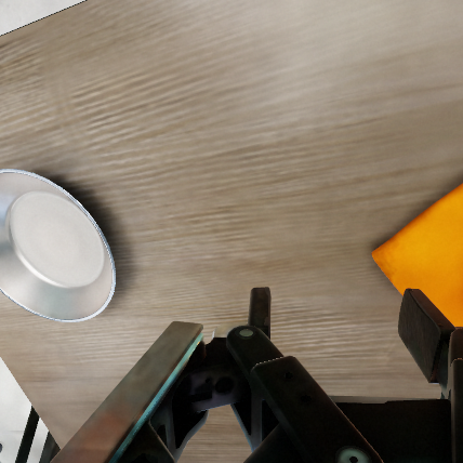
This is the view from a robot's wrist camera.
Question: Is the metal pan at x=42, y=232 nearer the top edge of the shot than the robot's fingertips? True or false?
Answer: true

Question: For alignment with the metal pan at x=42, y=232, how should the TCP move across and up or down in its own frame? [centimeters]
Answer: 22.2 centimeters left and 1.1 centimeters down

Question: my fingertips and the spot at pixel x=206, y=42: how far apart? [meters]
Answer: 0.178 meters

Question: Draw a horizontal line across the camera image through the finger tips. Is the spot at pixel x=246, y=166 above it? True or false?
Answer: true

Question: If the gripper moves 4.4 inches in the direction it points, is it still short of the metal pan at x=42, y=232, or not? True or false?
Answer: true

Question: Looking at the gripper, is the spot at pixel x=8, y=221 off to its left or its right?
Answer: left

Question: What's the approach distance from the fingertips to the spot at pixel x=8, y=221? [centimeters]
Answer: 16.6 centimeters

